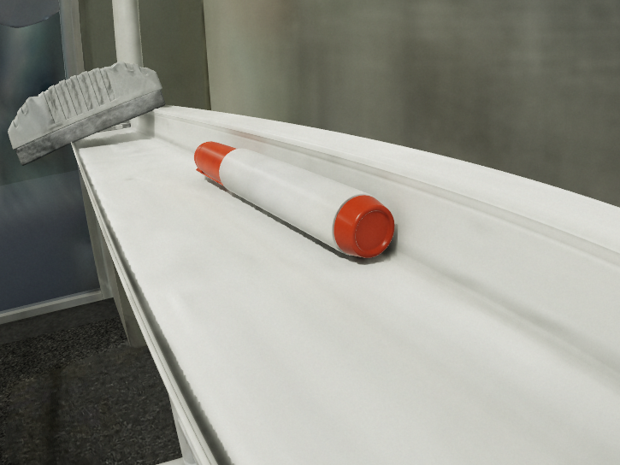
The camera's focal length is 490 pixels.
The image puts the spot at pixel [227, 74] at a depth of 1056 mm.
The camera's distance to the marker seen at [325, 209] comes out to 133 mm.
Along the camera's viewing axis, the spot at pixel [323, 179] is 147 mm out.
